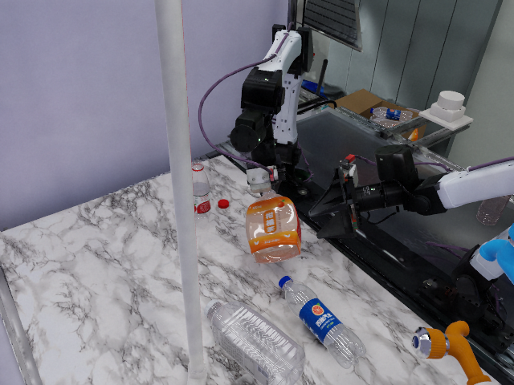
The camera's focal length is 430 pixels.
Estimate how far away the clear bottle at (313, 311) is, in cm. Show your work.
Actual size ≈ 22.3 cm
Endpoints: (285, 280), (358, 362)
Apparent size = √((358 - 285)² + (362 - 280)²) = 110 px
Depth = focal length × actual size / apparent size = 430 × 22.3 / 110 = 87.2 cm
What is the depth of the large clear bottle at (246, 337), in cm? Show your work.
Actual size ≈ 22.0 cm
Endpoints: (209, 308), (298, 379)
Apparent size = √((298 - 209)² + (379 - 308)²) = 114 px
Depth = focal length × actual size / apparent size = 430 × 22.0 / 114 = 83.0 cm
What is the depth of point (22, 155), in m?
1.093
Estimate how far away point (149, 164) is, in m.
1.356
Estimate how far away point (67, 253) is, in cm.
105.4
